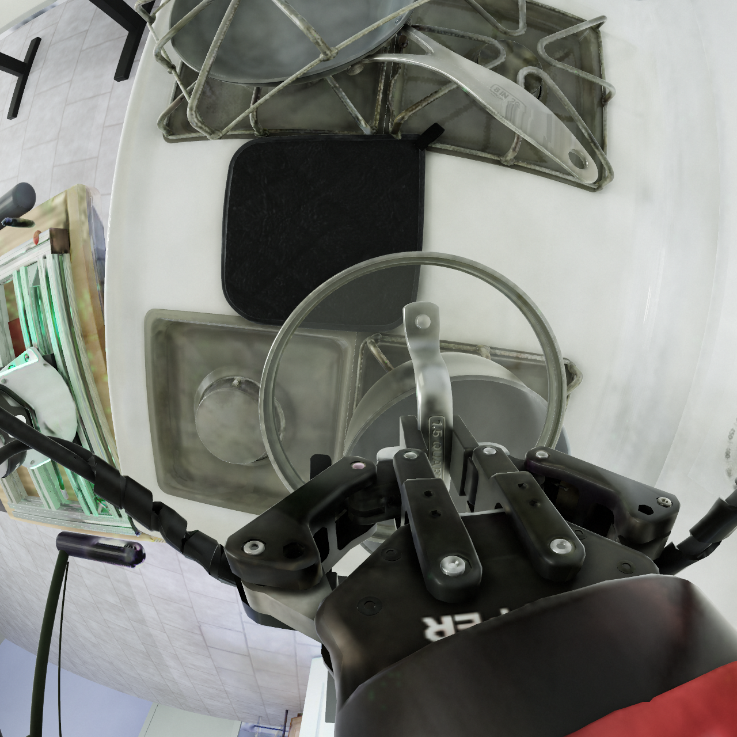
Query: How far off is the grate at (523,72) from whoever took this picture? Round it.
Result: approximately 23 cm
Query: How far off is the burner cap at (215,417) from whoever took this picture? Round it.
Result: approximately 34 cm
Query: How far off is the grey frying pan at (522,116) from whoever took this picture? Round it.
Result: approximately 18 cm
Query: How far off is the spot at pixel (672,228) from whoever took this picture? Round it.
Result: approximately 26 cm
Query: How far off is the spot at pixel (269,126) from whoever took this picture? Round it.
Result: approximately 30 cm
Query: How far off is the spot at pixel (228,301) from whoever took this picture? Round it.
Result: approximately 32 cm
